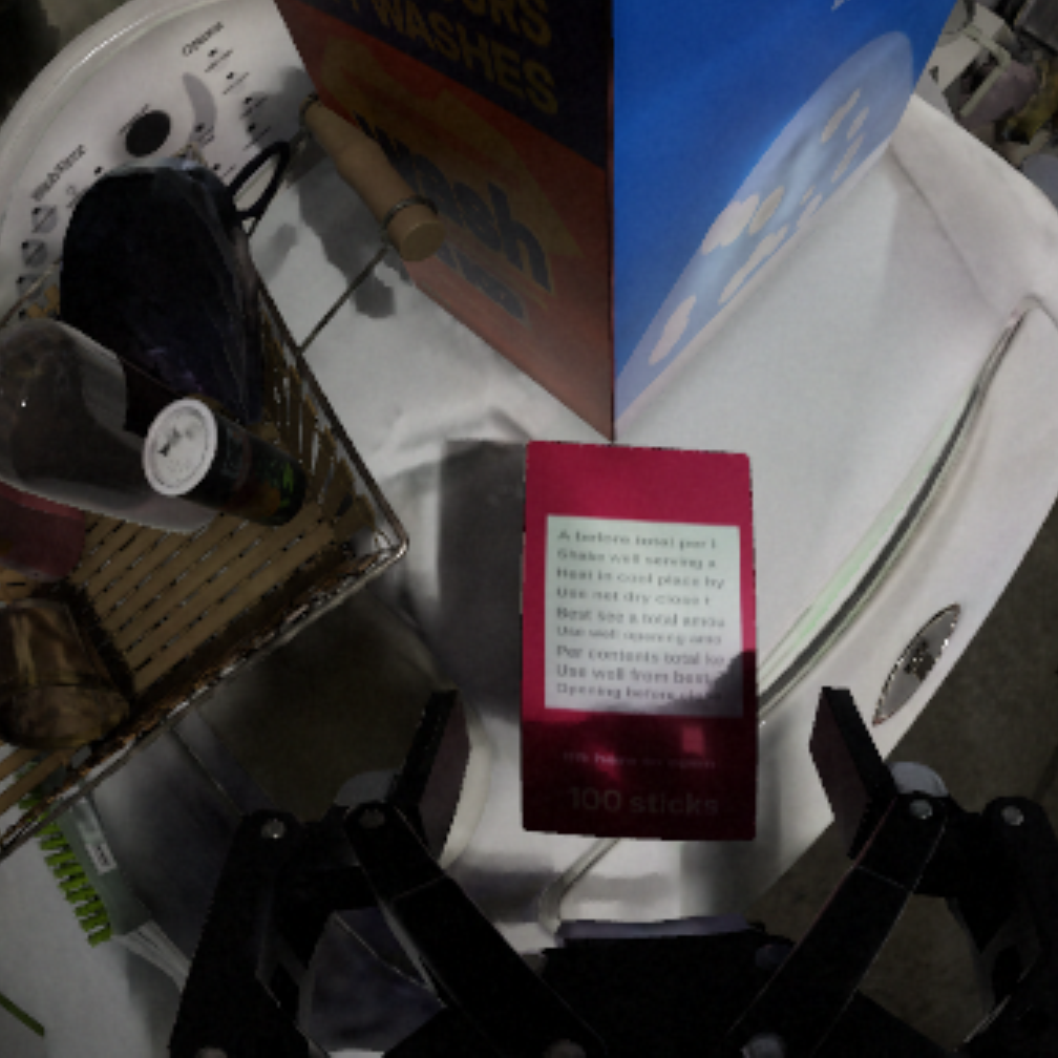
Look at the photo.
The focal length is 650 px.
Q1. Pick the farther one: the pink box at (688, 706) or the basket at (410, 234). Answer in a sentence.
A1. Of the pink box at (688, 706) and the basket at (410, 234), the one sitting further away is the basket.

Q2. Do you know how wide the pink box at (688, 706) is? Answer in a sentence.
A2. The true width of the pink box at (688, 706) is 6.6 centimeters.

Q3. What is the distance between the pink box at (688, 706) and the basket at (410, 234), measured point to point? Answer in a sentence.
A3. The 3D distance between the pink box at (688, 706) and the basket at (410, 234) comes to 16.9 centimeters.

